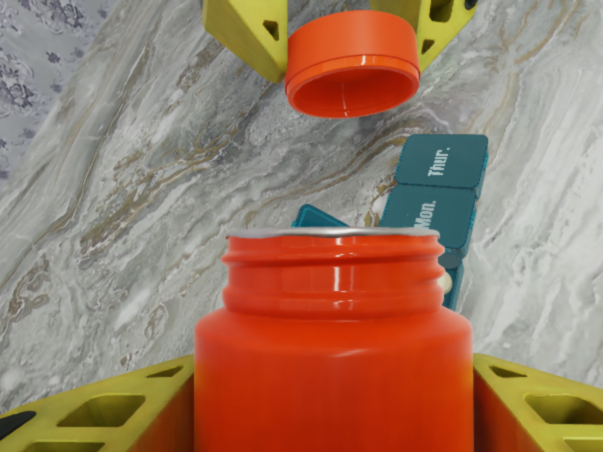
**How far left or right should I steer the arm to line up with the orange bottle cap?**
left 4mm

**In this picture, how far from the camera is the orange bottle cap?**
132mm

**in the cam frame, jaws up or down toward the orange bottle cap**
up

